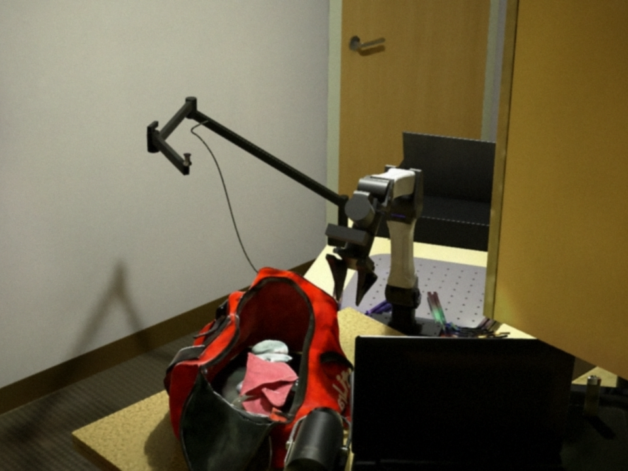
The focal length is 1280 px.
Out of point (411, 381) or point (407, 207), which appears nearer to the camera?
point (411, 381)

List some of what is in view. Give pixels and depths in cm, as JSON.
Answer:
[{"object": "pink cloth", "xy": [274, 383], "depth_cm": 284.8}, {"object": "laptop", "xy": [520, 390], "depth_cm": 208.2}, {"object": "cabinet door", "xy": [509, 14], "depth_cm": 179.7}]

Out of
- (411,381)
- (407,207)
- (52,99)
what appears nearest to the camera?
(411,381)

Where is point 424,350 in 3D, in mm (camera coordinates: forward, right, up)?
(2042, 176, -183)

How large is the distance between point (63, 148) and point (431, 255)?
1.283 metres

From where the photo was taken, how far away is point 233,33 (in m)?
4.541

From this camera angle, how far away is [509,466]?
84.57 inches

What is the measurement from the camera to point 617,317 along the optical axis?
181.3cm

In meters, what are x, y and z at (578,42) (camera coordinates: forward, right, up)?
(1.726, 0.356, 0.260)

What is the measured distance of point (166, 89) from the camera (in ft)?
14.462

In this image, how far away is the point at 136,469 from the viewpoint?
8.636ft

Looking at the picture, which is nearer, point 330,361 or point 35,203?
point 330,361

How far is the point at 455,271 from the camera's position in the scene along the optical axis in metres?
3.668

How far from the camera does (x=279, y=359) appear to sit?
2929 millimetres

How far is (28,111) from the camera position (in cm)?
404.5

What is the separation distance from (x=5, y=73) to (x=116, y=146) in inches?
20.53

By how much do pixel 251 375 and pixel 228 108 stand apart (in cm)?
197.9

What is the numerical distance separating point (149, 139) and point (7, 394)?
1.336 metres
